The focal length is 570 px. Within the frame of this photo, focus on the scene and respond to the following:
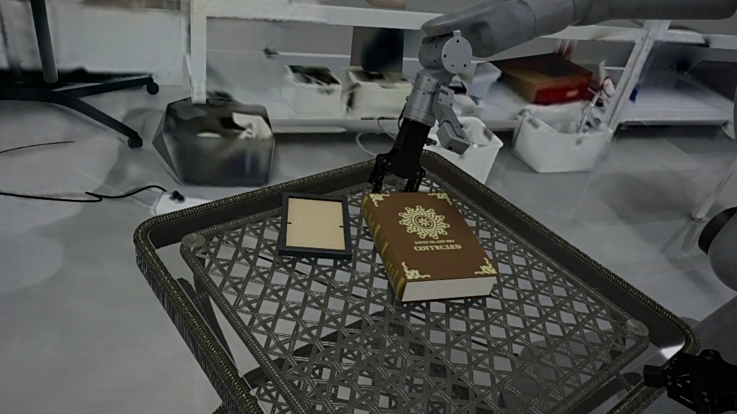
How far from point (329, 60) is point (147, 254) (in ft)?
7.067

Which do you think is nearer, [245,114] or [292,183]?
[292,183]

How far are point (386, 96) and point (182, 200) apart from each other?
903 mm

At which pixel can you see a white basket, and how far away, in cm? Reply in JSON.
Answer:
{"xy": [551, 141], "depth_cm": 254.2}

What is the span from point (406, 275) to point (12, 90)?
6.685 ft

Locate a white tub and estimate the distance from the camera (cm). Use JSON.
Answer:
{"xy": [304, 95], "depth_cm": 223.6}

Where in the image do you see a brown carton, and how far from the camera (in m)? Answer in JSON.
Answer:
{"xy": [517, 93], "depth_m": 2.607}

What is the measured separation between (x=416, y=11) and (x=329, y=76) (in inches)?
17.44

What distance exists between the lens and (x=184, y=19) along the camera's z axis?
8.291ft

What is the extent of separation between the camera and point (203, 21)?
202.0 cm

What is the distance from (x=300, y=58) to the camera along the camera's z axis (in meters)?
2.776

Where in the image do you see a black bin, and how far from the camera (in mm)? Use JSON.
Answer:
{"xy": [215, 139], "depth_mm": 2002}

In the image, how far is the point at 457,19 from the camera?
0.906m

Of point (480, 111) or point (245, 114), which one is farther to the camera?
point (480, 111)

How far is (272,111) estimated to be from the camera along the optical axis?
2.313 m

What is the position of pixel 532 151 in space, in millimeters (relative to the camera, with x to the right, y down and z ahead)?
(761, -258, 2637)

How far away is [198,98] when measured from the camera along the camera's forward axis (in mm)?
2179

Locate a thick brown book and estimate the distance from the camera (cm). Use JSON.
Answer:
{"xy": [407, 228], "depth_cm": 89.2}

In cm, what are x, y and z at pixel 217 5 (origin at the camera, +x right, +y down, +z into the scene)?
(-53.1, -71.1, 200.7)

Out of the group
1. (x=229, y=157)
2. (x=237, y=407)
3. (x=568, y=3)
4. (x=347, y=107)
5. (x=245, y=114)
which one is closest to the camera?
(x=237, y=407)

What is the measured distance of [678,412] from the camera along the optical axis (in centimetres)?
115.4

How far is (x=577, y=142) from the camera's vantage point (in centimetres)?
257.4
